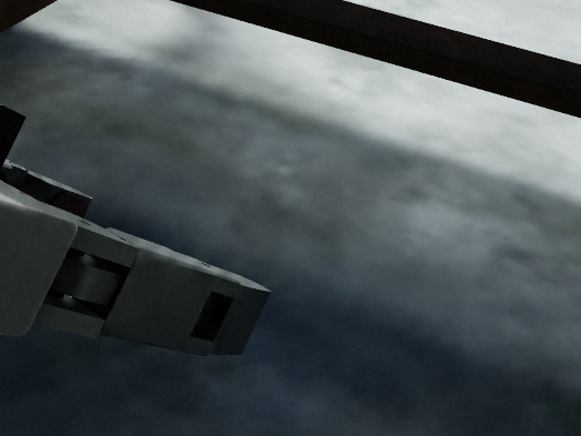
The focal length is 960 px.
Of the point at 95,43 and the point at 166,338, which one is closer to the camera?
the point at 166,338

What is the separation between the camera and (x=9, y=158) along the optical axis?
4.354 feet

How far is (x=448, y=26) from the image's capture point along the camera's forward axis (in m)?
1.785

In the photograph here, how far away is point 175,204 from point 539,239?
19.20 inches

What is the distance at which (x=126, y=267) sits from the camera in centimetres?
34.9

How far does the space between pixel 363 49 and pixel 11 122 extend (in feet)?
2.864

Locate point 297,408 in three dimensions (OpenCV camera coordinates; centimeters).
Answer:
(0.8, 20.0, 101.0)

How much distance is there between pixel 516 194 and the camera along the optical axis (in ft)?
4.459

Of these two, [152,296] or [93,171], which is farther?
[93,171]

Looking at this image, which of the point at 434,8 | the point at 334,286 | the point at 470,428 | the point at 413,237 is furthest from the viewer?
the point at 434,8

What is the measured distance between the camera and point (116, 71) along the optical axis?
154.3 centimetres

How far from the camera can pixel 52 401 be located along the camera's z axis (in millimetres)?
992

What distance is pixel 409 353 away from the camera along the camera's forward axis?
1.089 meters

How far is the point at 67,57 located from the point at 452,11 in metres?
0.744

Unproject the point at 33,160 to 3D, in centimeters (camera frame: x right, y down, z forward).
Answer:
(-35.5, -8.0, 132.8)

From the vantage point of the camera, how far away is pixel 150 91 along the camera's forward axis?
1.502 m

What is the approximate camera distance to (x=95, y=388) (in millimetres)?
1010

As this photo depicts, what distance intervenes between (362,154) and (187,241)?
1.076 ft

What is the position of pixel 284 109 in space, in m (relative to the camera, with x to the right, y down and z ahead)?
(-0.010, -0.170, 1.493)

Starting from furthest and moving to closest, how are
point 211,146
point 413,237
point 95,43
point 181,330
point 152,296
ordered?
1. point 95,43
2. point 211,146
3. point 413,237
4. point 181,330
5. point 152,296

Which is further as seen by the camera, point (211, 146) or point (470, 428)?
point (211, 146)

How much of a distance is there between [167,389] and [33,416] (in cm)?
13.7

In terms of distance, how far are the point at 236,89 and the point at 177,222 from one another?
361mm
